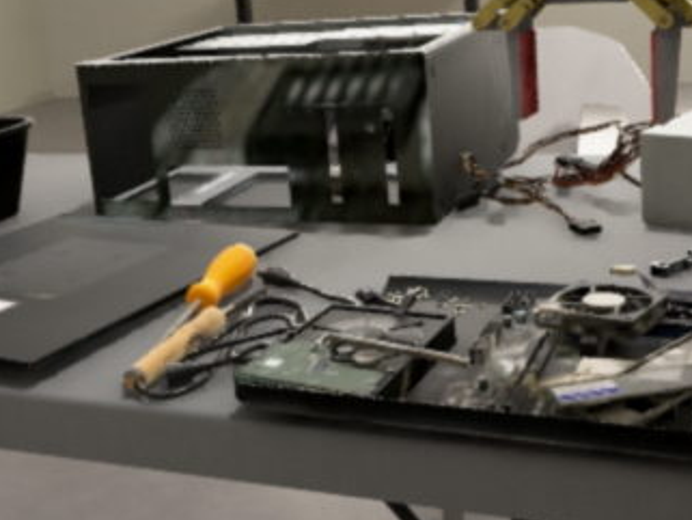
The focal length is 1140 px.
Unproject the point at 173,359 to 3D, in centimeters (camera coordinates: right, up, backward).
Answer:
(-12.4, -7.1, -82.2)

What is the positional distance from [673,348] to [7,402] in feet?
1.502

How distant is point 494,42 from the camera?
4.279 feet

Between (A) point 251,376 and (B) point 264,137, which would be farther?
(B) point 264,137

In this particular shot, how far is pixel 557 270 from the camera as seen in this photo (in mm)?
970

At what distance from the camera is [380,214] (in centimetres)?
114.5

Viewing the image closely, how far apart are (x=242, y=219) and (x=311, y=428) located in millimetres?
515

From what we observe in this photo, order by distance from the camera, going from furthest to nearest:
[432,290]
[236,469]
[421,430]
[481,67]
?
[481,67]
[432,290]
[236,469]
[421,430]

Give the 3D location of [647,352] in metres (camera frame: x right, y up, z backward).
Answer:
(0.199, -0.061, -0.768)

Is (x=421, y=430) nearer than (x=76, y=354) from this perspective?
Yes

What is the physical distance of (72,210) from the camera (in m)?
1.320

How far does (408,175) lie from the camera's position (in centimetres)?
112.0

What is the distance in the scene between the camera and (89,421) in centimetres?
78.7

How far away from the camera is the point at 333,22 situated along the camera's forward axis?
56.71 inches

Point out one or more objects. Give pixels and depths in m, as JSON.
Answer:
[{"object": "black computer side panel", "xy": [106, 266], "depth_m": 1.051}, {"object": "computer fan", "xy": [600, 316], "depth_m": 0.759}]

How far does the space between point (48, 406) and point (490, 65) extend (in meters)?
0.696

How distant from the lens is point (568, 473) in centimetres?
66.2

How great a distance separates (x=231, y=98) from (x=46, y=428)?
1.545ft
